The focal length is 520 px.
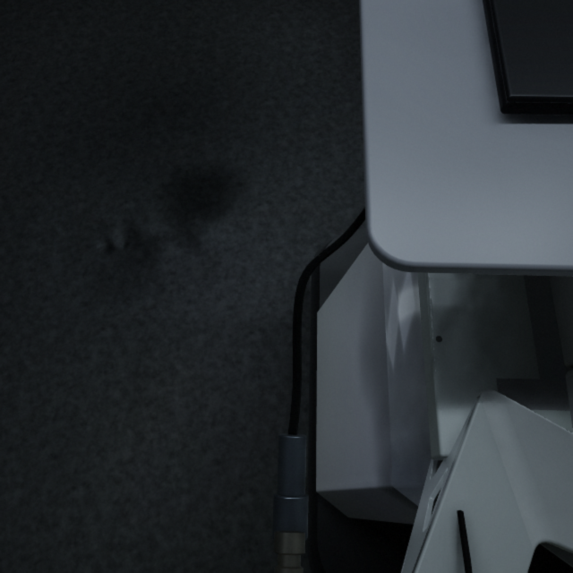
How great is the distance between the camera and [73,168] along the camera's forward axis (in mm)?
1364

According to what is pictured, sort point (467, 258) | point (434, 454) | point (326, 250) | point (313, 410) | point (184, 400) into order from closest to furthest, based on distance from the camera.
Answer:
1. point (467, 258)
2. point (326, 250)
3. point (434, 454)
4. point (313, 410)
5. point (184, 400)

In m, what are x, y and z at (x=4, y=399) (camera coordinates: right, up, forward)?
(-0.607, -0.243, 1.126)

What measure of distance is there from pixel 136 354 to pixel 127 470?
0.244m

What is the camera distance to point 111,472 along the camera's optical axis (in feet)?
3.489

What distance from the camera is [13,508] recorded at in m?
1.040

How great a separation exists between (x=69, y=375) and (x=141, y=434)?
0.214 metres

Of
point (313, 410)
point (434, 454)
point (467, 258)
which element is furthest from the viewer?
point (313, 410)

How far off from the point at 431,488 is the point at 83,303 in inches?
39.07

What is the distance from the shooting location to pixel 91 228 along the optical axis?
129.1 cm

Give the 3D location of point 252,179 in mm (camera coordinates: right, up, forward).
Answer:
(-86, 274, 1340)

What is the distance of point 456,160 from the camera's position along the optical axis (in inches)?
14.72

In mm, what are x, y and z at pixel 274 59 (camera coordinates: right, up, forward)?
(-35, 651, 1502)

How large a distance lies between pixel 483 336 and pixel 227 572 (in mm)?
775

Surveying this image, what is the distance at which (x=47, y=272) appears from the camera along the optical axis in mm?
1245

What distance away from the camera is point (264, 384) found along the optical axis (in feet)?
3.704

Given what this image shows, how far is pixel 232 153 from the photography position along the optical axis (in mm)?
1373

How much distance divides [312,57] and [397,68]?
1.196 m

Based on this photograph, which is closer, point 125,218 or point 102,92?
point 125,218

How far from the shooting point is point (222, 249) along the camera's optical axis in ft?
4.138

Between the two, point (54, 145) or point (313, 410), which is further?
point (54, 145)

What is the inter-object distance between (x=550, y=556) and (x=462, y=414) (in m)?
0.566

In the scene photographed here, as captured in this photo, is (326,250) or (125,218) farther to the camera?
(125,218)
